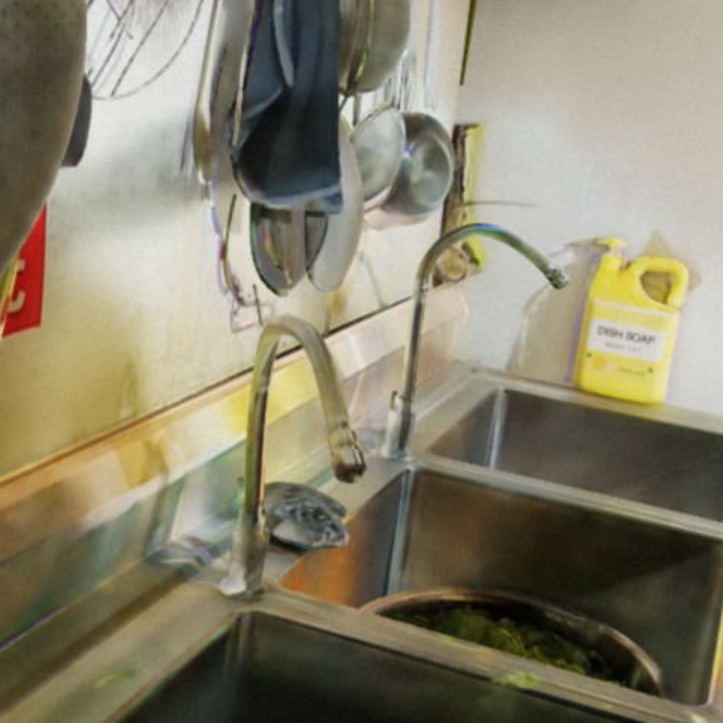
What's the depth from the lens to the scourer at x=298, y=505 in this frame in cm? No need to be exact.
115 centimetres
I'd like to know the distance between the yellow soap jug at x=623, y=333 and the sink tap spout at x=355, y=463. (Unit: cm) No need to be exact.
111 centimetres
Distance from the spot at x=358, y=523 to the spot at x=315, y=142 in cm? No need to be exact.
44 centimetres
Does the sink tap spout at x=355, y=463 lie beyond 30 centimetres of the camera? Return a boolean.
true
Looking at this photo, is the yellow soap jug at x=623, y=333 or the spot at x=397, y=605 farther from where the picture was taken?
the yellow soap jug at x=623, y=333
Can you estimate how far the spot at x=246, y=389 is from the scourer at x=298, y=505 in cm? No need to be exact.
14 centimetres
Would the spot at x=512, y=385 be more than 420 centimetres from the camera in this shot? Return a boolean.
false
